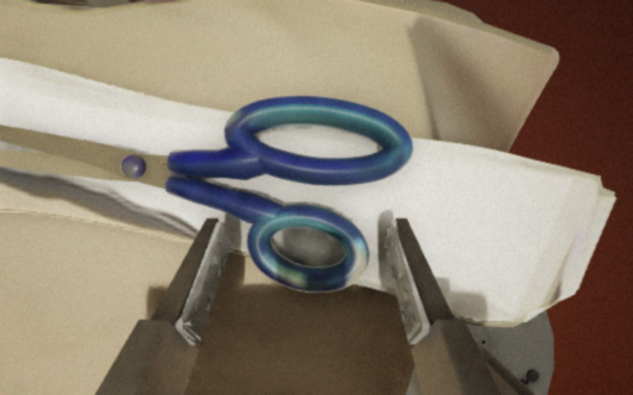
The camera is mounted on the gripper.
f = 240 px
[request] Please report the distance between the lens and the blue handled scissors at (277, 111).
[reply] 10.1 centimetres
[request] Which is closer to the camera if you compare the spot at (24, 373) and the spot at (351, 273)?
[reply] The spot at (351, 273)
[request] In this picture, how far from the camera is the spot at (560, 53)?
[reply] 92.4 centimetres
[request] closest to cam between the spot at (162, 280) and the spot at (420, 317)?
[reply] The spot at (420, 317)
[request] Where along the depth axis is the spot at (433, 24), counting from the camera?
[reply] 12.2 centimetres
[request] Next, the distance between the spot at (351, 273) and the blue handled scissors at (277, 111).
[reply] 7.4 centimetres
